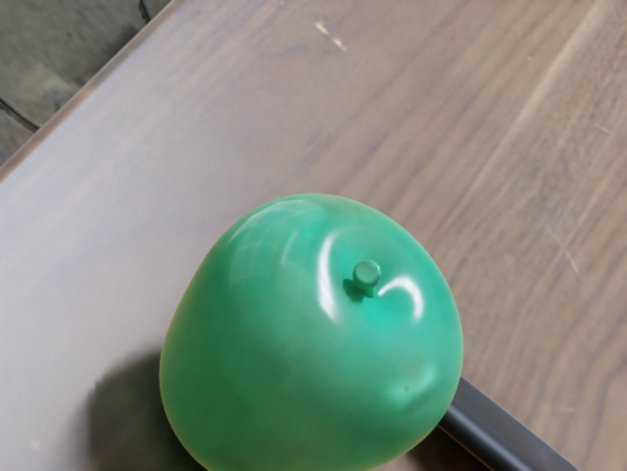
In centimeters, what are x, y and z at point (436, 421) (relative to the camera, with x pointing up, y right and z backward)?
(-4.5, 3.0, -51.7)

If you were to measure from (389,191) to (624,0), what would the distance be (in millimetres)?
189

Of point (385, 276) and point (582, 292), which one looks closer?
point (385, 276)

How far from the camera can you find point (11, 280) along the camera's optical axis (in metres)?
0.54

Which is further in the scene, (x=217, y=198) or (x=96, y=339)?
(x=217, y=198)

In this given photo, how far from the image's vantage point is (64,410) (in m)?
0.53

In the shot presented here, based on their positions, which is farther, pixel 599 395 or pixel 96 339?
pixel 599 395

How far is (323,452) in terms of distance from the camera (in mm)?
503

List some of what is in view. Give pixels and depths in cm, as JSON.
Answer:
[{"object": "green toy apple", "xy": [320, 299], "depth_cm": 49.6}]

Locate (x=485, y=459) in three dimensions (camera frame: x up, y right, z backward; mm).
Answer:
(-62, 48, -585)

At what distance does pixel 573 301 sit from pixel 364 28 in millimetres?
111

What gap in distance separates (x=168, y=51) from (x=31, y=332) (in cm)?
12.2

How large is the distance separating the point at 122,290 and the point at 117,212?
26mm

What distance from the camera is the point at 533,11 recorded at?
0.75 m

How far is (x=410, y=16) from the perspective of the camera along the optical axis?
2.319 ft

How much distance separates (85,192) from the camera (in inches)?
22.48

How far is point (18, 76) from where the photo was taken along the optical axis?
1867mm

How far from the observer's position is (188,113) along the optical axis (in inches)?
24.15
